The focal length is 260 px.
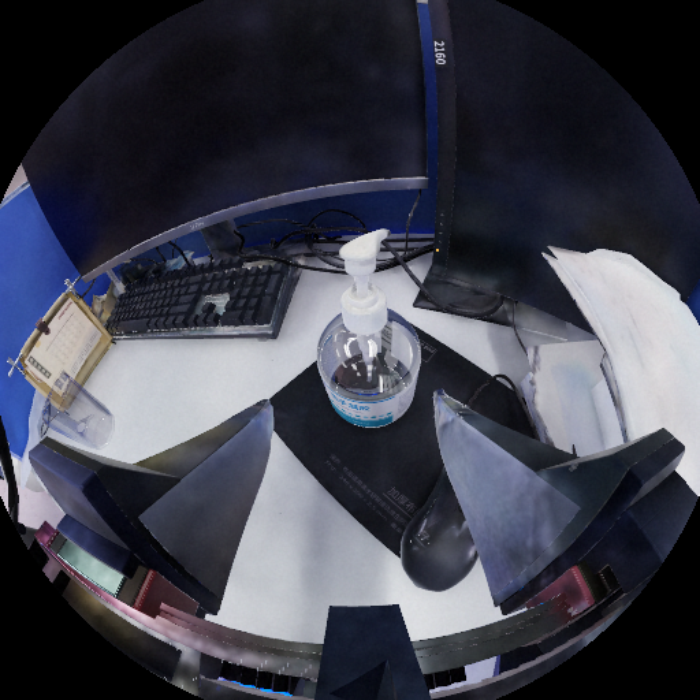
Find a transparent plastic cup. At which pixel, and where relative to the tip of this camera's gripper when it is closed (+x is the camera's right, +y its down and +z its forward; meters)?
(69, 398), offset (-0.352, 0.036, 0.085)

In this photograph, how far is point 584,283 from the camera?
0.466ft

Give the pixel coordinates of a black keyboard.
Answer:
(261, 291)

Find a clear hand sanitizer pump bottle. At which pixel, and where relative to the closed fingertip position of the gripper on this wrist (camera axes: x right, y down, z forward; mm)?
(379, 397), offset (19, 10, 87)

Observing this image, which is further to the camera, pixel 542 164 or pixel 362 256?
pixel 542 164

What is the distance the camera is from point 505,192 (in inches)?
8.23

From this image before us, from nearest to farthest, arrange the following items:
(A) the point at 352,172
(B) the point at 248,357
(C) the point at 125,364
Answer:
(A) the point at 352,172 < (B) the point at 248,357 < (C) the point at 125,364

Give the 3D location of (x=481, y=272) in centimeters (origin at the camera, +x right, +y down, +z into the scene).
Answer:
(17.0, -10.0, 29.8)

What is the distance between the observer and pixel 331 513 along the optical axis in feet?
0.651

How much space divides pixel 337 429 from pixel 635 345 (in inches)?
10.51

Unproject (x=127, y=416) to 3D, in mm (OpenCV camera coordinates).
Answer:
(-326, 97, 276)

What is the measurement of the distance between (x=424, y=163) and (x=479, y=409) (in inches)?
11.39

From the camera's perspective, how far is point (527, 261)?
0.250 m

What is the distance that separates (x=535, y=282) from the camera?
0.260 meters

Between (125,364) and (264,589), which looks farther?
(125,364)

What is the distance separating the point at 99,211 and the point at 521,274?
23.74 inches

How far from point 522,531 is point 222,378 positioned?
1.077ft

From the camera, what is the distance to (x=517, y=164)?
0.587 ft

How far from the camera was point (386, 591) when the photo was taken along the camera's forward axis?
5.88 inches

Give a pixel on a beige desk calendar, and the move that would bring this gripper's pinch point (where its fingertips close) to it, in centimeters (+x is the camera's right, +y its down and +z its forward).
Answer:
(66, 341), offset (-54.2, -4.1, 18.5)

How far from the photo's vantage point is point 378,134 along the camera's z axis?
22.3cm
